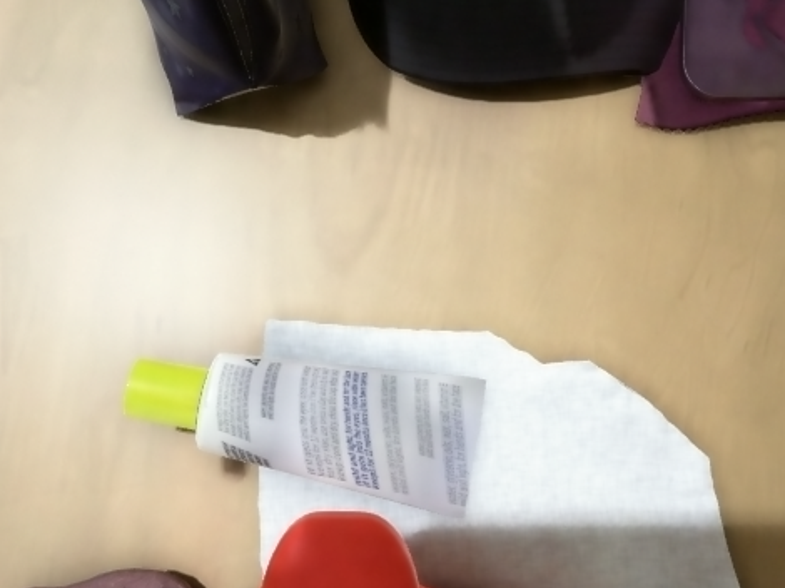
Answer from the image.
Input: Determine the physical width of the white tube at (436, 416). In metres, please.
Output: 0.043 m
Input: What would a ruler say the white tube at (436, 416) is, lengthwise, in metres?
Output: 0.100 m
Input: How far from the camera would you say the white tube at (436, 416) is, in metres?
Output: 0.210 m
